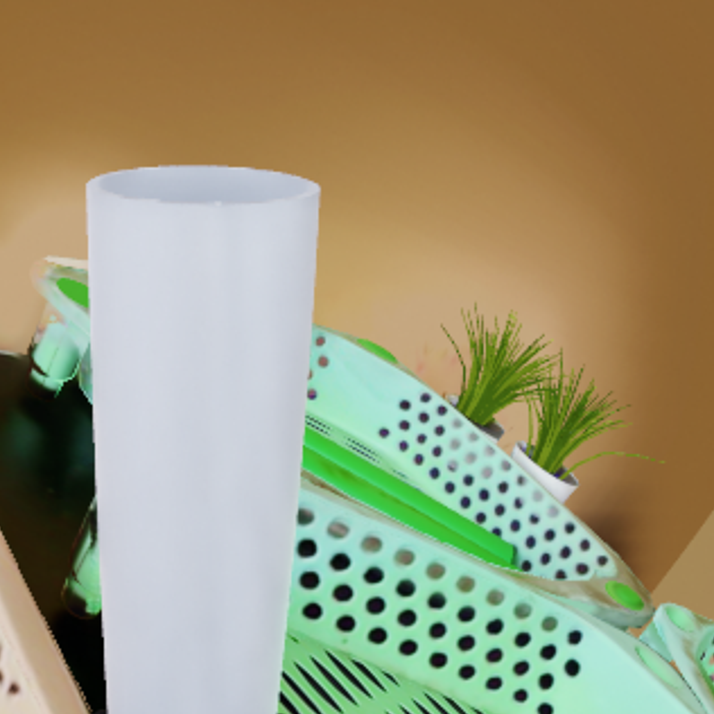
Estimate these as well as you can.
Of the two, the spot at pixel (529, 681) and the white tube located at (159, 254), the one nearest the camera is the white tube located at (159, 254).
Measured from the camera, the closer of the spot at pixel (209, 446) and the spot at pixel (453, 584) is the spot at pixel (209, 446).
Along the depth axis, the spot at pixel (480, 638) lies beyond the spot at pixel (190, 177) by 0.301 m.
